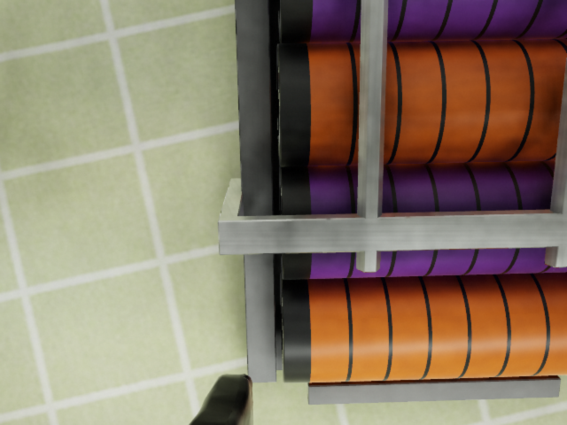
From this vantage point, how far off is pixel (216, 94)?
Depth: 193 mm.
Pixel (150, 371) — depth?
I'd estimate 190 mm.
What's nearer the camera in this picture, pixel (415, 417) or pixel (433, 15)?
Should be pixel (433, 15).
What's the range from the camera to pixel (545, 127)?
130 mm, roughly.
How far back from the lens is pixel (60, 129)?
Looks like 191 mm.
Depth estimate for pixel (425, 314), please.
It's roughly 143 mm from the lens.
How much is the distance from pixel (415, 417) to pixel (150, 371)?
Looks like 91 mm.
